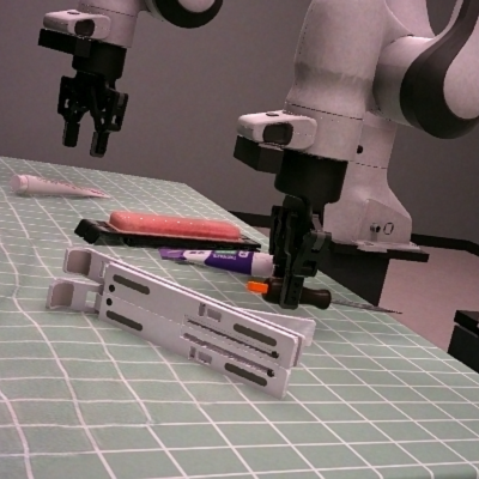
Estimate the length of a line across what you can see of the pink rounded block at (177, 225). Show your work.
Physical span ≈ 19.7 cm
Endpoints: (108, 219), (240, 232)
Span in the image = √((240 − 108)² + (232 − 219)²) = 133 px
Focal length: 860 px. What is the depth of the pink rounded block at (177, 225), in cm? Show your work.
Depth = focal length × physical span / span in the image = 860 × 19.7 / 133 = 127.4 cm
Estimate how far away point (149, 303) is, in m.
0.81
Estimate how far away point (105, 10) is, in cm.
123.7
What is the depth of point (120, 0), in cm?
124.4
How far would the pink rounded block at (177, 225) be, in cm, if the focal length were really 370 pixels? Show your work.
Depth = focal length × physical span / span in the image = 370 × 19.7 / 133 = 54.8 cm
